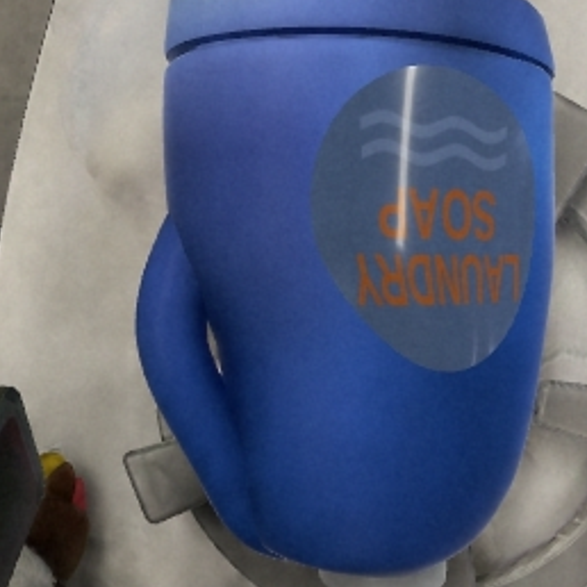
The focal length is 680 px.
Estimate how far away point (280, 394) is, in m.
0.104
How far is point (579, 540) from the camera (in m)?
0.145
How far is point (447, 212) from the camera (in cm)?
10.0
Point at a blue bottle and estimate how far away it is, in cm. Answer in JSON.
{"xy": [324, 299], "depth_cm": 9.9}
